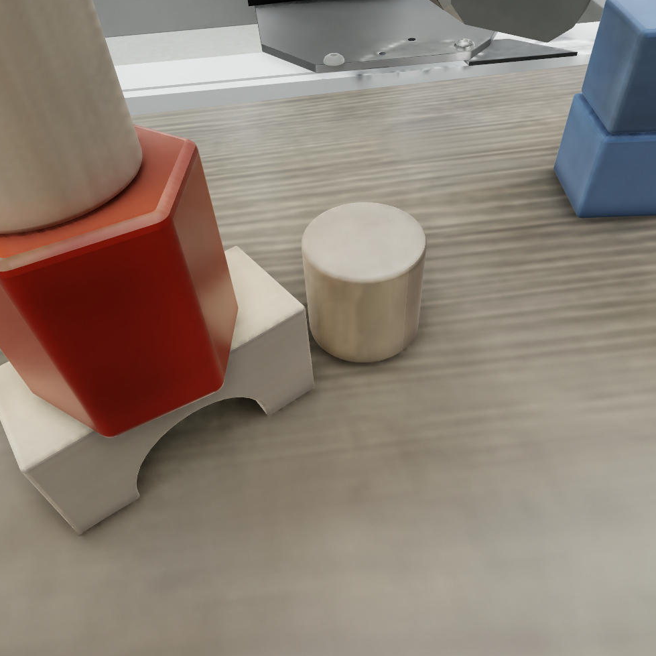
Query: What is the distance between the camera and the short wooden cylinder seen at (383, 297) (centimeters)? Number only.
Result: 12.5
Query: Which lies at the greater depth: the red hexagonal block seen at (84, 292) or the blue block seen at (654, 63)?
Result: blue block
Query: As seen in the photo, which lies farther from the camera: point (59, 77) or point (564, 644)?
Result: point (564, 644)
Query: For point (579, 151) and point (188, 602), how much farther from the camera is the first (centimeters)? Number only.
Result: 6.7
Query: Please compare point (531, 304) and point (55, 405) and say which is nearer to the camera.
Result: point (55, 405)
